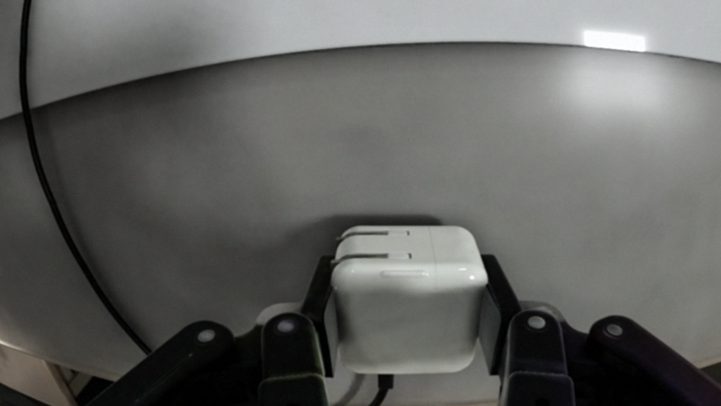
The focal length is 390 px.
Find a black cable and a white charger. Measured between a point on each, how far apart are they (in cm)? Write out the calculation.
Black cable: pixel (92, 279), depth ≈ 14.3 cm
White charger: pixel (411, 275), depth ≈ 10.3 cm
Gap across the image ≈ 14.7 cm
Depth gap = 14.3 − 10.3 = 4.0 cm
Distance = √(gap across the image² + depth gap²) = √(14.7² + 4.0²) = 15.2 cm
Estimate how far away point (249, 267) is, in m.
0.145
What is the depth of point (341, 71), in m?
0.121
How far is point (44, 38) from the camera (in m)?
0.105
